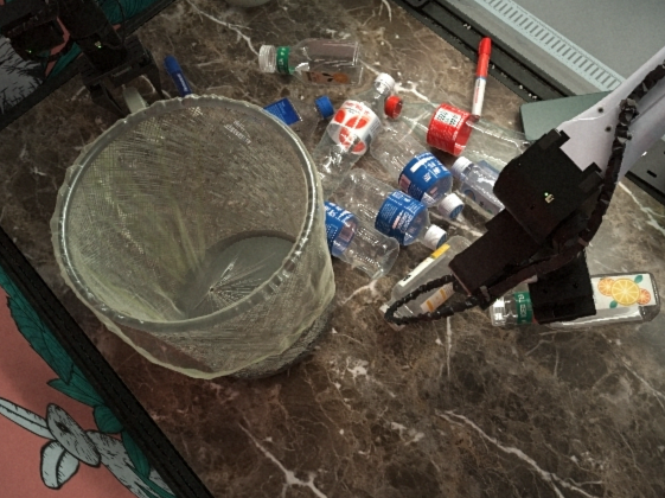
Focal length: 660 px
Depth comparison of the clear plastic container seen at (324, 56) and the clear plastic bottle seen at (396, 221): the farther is the clear plastic container.
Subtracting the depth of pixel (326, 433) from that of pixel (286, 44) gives 27 centimeters.
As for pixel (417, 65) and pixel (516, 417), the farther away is pixel (417, 65).
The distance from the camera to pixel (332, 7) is 114 centimeters.
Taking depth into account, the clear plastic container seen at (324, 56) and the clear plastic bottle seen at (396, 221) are 31 centimeters apart.
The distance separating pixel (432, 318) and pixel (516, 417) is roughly 30 centimeters.
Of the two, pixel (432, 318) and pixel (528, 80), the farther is pixel (528, 80).
